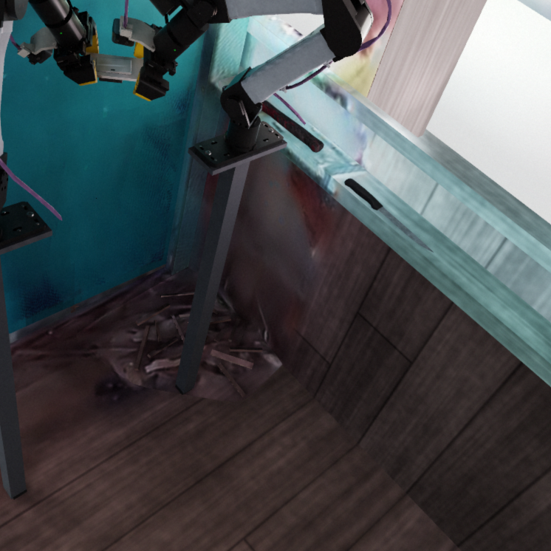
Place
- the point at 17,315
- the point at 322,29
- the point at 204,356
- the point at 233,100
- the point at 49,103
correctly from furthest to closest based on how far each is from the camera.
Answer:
the point at 204,356, the point at 17,315, the point at 49,103, the point at 233,100, the point at 322,29

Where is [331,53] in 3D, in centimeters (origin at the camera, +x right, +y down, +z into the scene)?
(9.8, -38.8, 116.9)

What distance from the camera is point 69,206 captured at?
1.830m

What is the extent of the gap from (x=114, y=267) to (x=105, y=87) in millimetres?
709

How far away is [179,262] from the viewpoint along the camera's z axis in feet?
7.811

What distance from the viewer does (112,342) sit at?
2.120 meters

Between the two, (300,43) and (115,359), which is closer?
(300,43)

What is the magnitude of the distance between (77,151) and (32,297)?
1.692 ft

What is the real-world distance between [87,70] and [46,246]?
2.387 feet

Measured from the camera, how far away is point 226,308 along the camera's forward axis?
2328mm

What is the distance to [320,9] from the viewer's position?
44.44 inches

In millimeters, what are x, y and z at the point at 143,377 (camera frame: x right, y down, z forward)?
(-415, 324, 2065)

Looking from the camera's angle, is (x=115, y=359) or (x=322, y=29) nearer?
(x=322, y=29)

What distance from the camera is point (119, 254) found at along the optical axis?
2154 millimetres

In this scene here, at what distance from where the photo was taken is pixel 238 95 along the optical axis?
128.5 cm

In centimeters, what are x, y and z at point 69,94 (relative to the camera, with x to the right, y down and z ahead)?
(-48.3, -42.2, 156.9)

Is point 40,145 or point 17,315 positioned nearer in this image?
point 40,145

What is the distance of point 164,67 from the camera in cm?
129.1

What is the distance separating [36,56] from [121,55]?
0.348 metres

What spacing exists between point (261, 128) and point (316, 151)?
31.6 cm

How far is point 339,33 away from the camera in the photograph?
112.9 centimetres

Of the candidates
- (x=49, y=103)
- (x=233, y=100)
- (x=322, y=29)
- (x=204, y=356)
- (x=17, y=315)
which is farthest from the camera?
(x=204, y=356)

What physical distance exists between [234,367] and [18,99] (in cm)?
105.8
